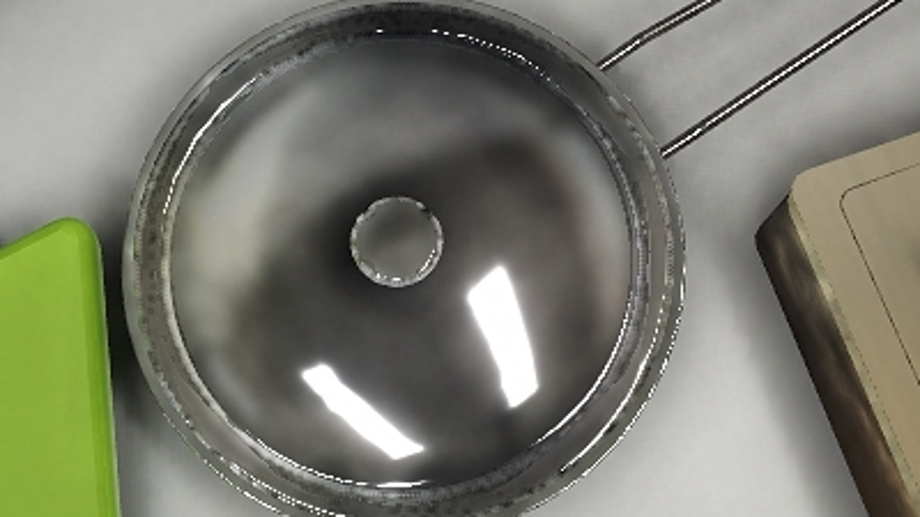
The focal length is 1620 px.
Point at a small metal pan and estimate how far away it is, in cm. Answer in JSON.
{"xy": [164, 400], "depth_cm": 29.2}
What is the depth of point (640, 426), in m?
0.309
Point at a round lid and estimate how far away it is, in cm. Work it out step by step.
Position in the image: (311, 286)
Edges: (133, 265), (673, 265)
Apparent size = 673 - 133 = 540 px
Physical size: about 9.6 cm
Distance = focal length * physical size / apparent size = 1620 * 9.6 / 540 = 28.8 cm
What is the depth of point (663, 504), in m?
0.306
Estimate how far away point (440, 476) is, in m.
0.284
